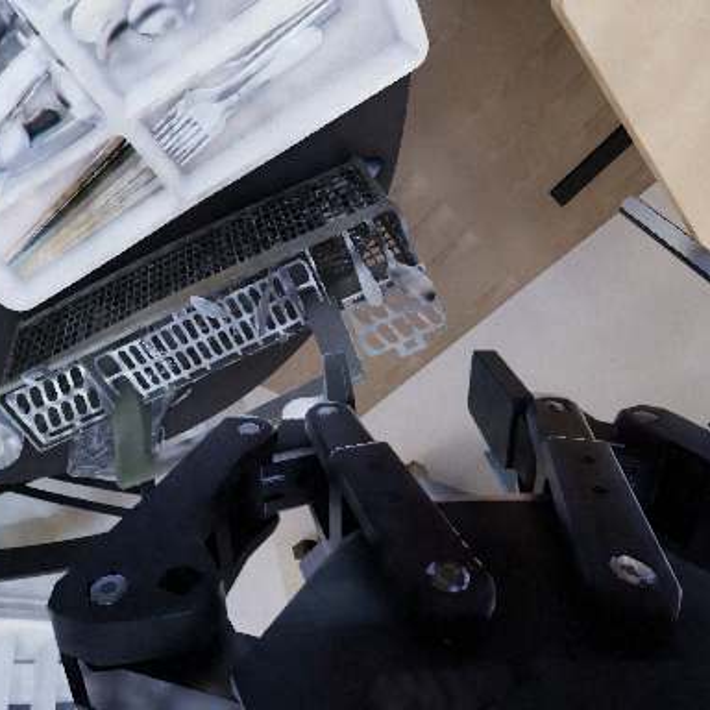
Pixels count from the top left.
What horizontal-and-vertical displacement aligns the gripper with the white cutlery tray at pixel (211, 39)?
A. right: 11.6 cm / up: 15.3 cm B. left: 11.6 cm / down: 15.3 cm C. right: 11.6 cm / down: 15.3 cm D. left: 11.6 cm / up: 15.3 cm
Answer:
D
How far above or below the gripper's pointing line does the grey basket at pixel (130, 405) sit in the in-hand camera?
A. down: 18.6 cm B. up: 18.6 cm
Answer:
A
I want to touch the fork at pixel (217, 126). How should I move, in my own frame?
A. left: 12.2 cm / up: 8.3 cm / forward: 42.2 cm B. right: 12.2 cm / down: 8.3 cm / forward: 42.2 cm C. left: 12.2 cm / down: 8.3 cm / forward: 42.2 cm D. right: 12.2 cm / up: 8.3 cm / forward: 42.2 cm
Answer:
A
Self-check: in my camera frame, up or down to aim at point (193, 202)?
A. up B. down
Answer:
A
How much approach distance remains between the fingertips and the white cutlery tray at pixel (211, 39)?
A. 81.5 cm B. 38.7 cm
Answer:
B
Tell me the distance from the camera to the grey basket at pixel (130, 405).
A. 30.1 cm B. 54.8 cm
Answer:
B
What do the fingertips have to move, sideways, up/down and forward/back, to reach point (601, 58)?
A. right: 21.3 cm / down: 13.4 cm / forward: 33.1 cm B. right: 21.3 cm / up: 13.4 cm / forward: 33.1 cm C. left: 21.3 cm / down: 13.4 cm / forward: 33.1 cm D. left: 21.3 cm / up: 13.4 cm / forward: 33.1 cm
Answer:
B
